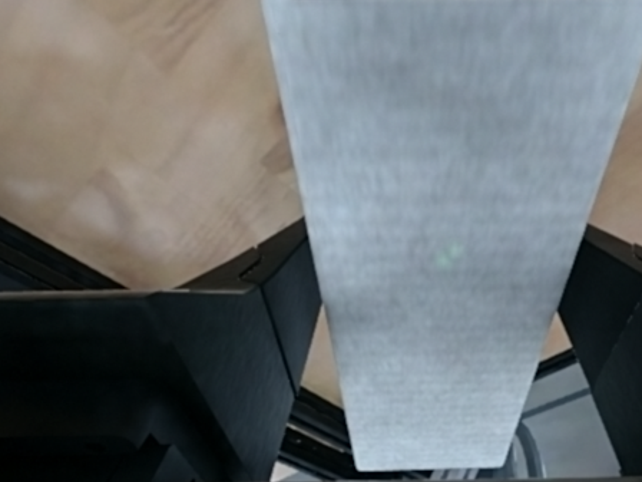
straight-line distance the spot at column 275, row 340 to the cardboard box at column 406, row 155 (centimetres):
4.8
straight-line distance the spot at column 55, row 164 to the spot at column 433, row 132 (centimetres):
19.5
straight-line distance the spot at column 605, row 323 to the spot at column 99, row 138 (centimetres):
20.8
